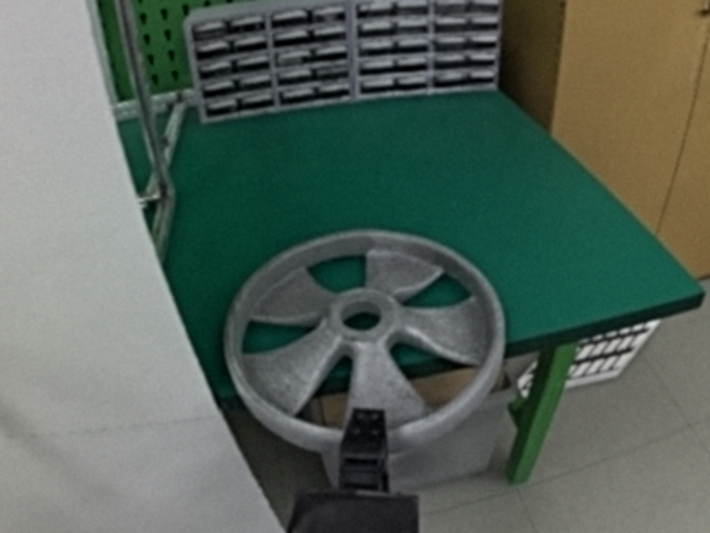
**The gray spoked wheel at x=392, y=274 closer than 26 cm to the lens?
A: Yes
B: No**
B: No

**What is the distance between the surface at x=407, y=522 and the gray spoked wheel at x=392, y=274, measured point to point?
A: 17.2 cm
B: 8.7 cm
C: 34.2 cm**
C: 34.2 cm

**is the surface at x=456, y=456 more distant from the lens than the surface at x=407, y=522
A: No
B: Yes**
B: Yes

